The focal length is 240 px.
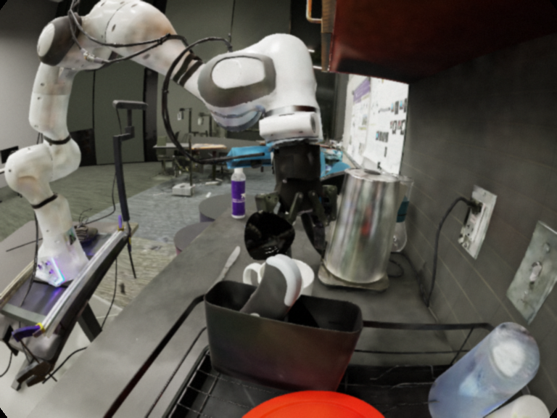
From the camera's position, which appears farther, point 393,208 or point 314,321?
point 393,208

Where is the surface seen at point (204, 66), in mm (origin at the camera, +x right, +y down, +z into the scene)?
(-104, -202, 281)

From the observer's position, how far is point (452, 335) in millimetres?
299

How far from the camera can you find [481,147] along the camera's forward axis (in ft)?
0.95

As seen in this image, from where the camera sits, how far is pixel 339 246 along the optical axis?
1.517 ft

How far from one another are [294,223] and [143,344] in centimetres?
58.1

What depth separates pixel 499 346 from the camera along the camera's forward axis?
11.5 centimetres

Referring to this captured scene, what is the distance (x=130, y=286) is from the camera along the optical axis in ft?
5.08

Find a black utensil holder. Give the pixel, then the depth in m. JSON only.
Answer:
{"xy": [303, 352], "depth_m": 0.191}

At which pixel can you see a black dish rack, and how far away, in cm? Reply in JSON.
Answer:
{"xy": [490, 329], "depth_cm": 19.1}

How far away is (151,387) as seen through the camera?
227 millimetres

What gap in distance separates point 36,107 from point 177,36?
38.1cm

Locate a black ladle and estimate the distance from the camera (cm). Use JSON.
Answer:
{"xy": [267, 241], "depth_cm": 26.8}

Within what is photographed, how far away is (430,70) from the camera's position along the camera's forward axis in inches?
16.87

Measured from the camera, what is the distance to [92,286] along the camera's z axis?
533 millimetres

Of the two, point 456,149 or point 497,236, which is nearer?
point 497,236

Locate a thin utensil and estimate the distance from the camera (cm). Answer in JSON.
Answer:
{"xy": [228, 263], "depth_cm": 53.6}

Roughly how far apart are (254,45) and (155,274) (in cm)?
192.5

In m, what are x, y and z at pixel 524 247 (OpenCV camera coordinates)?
(0.317, 0.049, 0.183)

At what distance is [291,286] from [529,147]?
35.2 centimetres

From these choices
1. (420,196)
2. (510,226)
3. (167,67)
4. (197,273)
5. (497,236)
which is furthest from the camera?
(420,196)
